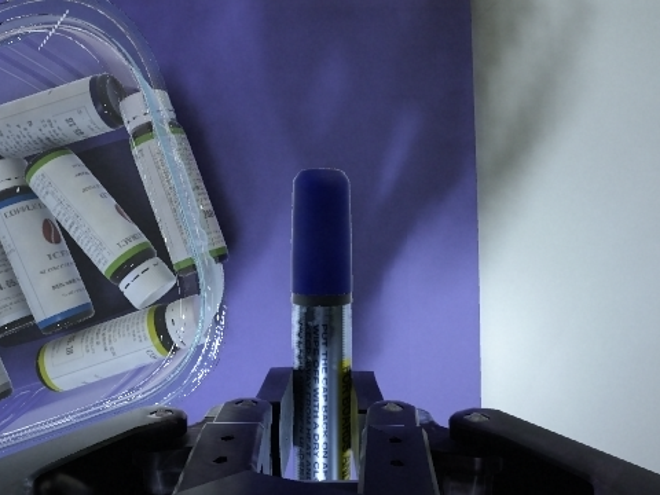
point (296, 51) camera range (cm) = 24.8
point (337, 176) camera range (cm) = 15.8
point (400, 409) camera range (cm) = 13.0
